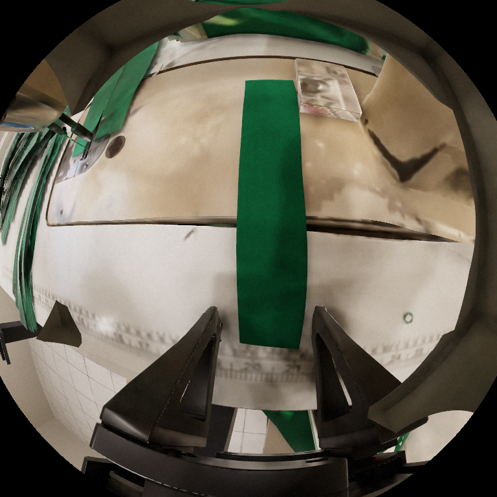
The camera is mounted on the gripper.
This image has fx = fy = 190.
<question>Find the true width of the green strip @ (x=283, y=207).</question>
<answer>39 mm</answer>
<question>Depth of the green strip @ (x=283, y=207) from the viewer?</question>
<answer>108 mm</answer>
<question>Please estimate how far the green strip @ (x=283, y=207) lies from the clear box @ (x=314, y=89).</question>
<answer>100 mm</answer>
